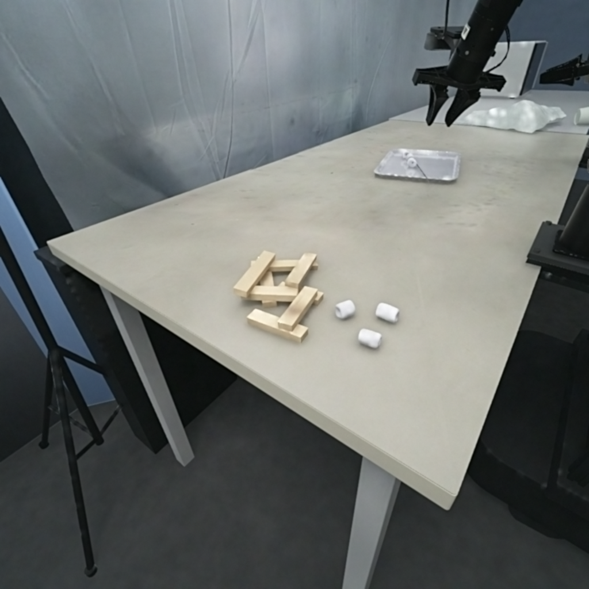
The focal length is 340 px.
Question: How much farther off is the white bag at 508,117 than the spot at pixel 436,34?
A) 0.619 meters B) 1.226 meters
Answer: A

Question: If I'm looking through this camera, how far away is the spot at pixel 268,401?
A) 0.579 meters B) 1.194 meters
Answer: B

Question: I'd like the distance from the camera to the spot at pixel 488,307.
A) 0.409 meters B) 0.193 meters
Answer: A

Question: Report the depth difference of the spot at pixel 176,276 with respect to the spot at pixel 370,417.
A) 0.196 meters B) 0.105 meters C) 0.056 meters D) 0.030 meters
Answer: A

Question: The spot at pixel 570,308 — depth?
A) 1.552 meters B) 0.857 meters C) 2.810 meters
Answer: A

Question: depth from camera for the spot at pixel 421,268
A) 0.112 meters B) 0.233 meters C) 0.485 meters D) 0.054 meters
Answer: C

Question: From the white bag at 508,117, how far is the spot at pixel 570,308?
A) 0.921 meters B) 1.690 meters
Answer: A

